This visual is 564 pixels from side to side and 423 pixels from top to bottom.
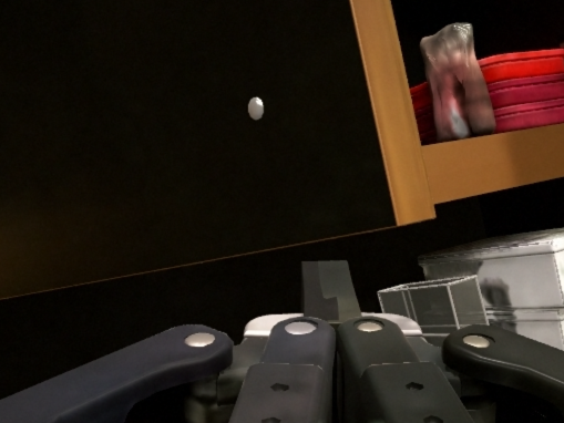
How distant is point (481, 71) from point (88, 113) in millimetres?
546

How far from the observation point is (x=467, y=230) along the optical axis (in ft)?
3.62

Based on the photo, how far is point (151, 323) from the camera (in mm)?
866

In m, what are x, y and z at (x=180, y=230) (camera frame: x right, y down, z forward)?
(-0.040, 0.008, 0.309)

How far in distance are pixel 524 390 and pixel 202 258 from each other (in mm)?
190

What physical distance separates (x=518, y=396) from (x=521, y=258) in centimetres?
67.8

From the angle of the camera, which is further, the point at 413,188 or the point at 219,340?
the point at 413,188

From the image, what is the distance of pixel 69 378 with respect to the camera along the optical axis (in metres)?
0.12

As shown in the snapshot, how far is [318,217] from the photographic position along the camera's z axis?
0.822 feet

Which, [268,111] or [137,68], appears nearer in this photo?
[268,111]

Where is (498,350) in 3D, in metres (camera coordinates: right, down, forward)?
(0.036, 0.023, 0.129)

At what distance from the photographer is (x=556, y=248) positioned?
74.4 centimetres

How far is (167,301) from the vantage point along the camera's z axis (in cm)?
87.8

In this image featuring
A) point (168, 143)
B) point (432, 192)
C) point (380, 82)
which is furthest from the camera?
point (432, 192)

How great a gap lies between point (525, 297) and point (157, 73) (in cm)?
58.4

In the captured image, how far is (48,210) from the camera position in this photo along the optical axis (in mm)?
391

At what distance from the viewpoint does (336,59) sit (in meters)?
0.24
